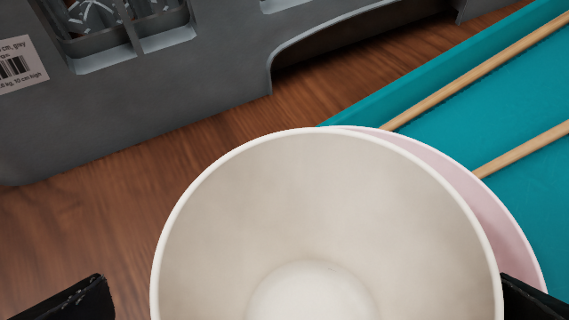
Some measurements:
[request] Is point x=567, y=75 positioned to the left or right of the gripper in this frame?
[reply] Pretty sure it's right.
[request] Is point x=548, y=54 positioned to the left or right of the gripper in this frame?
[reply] Pretty sure it's right.
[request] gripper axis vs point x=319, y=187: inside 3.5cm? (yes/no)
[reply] yes
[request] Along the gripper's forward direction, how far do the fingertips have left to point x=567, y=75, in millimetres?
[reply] It's 167mm.
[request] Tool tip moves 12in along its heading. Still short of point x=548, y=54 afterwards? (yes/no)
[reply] no
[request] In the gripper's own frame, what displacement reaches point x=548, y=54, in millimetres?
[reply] You'd move 170mm right, 33mm up and 184mm forward.
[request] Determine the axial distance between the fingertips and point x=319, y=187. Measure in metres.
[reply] Still 0.036m.
